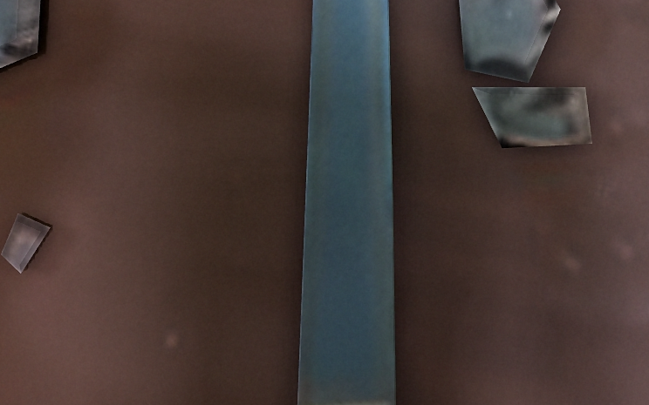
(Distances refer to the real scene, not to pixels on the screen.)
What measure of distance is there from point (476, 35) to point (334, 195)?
4.8 centimetres

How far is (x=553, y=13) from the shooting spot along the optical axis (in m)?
0.173

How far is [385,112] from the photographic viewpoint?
0.160 meters

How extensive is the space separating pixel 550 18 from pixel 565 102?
0.73 inches

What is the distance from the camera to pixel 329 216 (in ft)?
0.521

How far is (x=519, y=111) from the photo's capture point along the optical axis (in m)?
0.174

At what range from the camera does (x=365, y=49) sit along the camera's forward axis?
0.160 meters

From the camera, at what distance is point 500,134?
0.576 ft

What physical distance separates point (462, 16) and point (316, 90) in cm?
3.9

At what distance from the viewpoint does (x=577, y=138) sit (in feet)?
0.572

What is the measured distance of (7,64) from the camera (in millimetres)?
177

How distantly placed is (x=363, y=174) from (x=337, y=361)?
0.037 metres

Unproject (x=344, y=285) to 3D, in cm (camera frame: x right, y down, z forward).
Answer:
(0.4, 1.6, 15.8)

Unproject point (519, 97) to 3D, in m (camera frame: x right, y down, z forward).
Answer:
(0.043, -0.023, 0.175)
